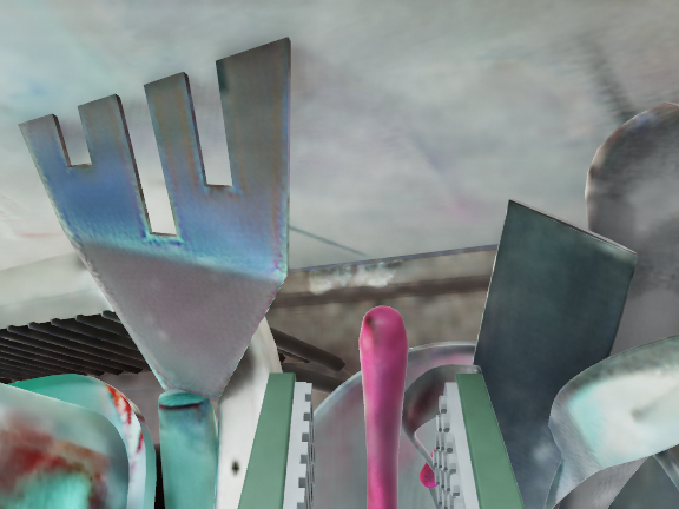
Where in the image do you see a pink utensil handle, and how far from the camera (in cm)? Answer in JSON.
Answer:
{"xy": [388, 358], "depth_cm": 12.5}

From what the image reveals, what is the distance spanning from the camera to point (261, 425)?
0.104m

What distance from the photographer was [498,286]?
117 millimetres

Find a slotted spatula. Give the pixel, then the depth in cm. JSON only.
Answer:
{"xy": [228, 243], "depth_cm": 13.2}

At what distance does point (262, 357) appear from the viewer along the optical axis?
0.542ft

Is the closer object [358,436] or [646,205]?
[646,205]

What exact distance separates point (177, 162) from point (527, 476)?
100 millimetres

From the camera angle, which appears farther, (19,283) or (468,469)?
(19,283)

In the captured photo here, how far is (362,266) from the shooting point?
0.252m

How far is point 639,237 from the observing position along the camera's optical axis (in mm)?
122

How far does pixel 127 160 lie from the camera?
0.431 feet

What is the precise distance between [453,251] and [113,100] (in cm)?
14.1

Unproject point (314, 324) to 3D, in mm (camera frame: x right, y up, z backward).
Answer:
(-12, -32, -289)

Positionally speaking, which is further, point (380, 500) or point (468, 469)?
point (380, 500)

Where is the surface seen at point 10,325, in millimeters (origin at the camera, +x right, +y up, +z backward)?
(-142, -31, -275)

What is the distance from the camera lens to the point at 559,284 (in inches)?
4.22

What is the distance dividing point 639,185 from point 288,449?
78 millimetres

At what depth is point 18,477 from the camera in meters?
0.139
